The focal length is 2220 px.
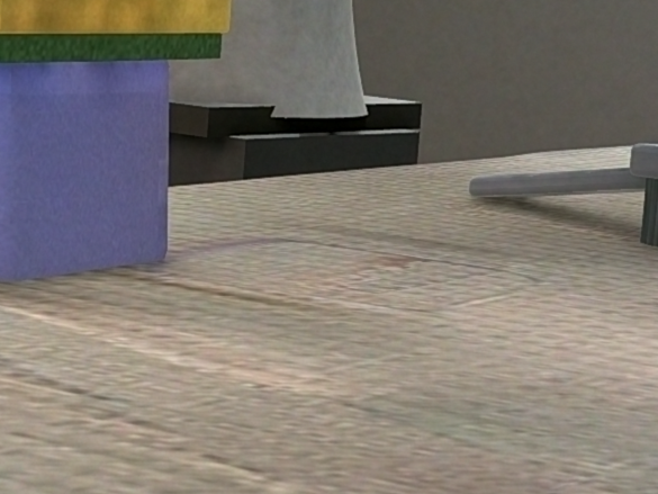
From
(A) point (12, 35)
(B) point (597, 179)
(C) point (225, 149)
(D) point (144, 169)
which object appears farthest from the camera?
(C) point (225, 149)

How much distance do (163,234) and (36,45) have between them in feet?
0.247

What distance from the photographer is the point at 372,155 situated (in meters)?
1.056

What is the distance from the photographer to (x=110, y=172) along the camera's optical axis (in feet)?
1.806

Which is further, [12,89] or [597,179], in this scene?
[597,179]

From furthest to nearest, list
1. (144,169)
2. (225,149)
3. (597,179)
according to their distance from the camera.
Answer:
(225,149) → (597,179) → (144,169)

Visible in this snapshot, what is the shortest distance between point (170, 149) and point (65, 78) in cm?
46.6

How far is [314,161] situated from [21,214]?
50.2cm

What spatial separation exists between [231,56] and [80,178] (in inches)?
18.33

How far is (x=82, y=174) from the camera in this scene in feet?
1.773

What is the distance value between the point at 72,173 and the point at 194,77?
46.4 centimetres

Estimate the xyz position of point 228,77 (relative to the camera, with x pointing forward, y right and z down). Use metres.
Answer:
(0.999, -0.045, -0.077)

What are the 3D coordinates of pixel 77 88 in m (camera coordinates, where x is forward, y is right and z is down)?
(0.536, -0.061, -0.038)

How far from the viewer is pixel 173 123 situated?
3.203 ft

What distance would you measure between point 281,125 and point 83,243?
472 mm

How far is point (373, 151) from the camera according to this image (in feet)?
3.465

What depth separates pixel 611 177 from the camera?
27.74 inches

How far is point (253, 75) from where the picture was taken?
1.002 m

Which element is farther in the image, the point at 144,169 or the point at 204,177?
the point at 204,177

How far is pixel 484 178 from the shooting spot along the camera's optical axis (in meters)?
0.770

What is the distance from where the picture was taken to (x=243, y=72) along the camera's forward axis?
1.001 metres

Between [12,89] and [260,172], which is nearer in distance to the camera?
[12,89]

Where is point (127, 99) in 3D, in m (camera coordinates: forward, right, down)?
(0.555, -0.050, -0.037)
